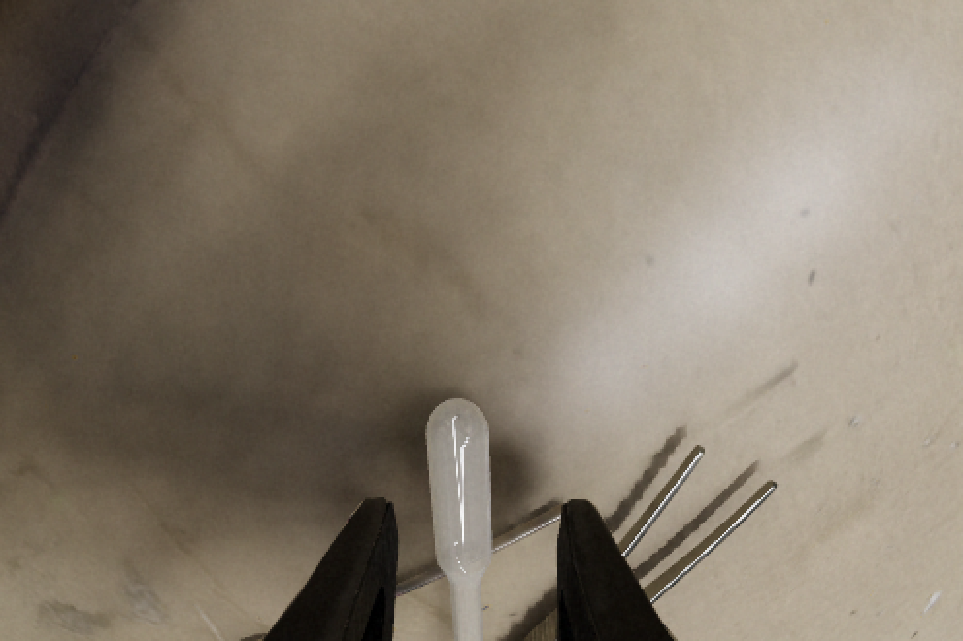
Query: For the fingertips to meet the spot at (x=171, y=90), what sideways, vertical and forward/back shift is required? [centimeters]
Result: left by 5.0 / up by 6.7 / forward by 2.7
Query: Relative to the gripper's current aim, how far over and up or down is the spot at (x=307, y=436)? [centimeters]
Result: left by 3.2 / up by 0.6
Query: How far does the hand have to reach forward to get level with the spot at (x=307, y=436)? [centimeters]
Result: 1.5
